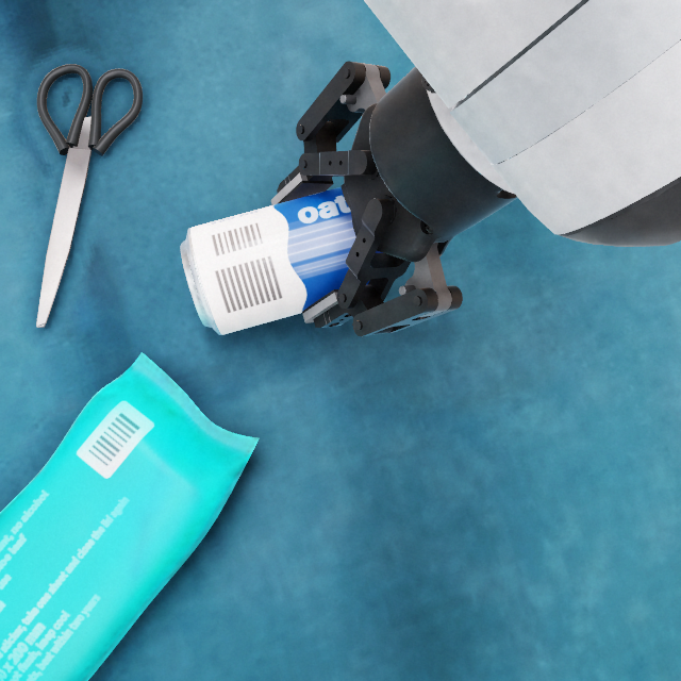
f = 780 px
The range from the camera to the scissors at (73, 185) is 49.7cm.
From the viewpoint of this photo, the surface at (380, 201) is 37.6cm away.
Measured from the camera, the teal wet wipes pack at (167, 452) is 43.3cm away.
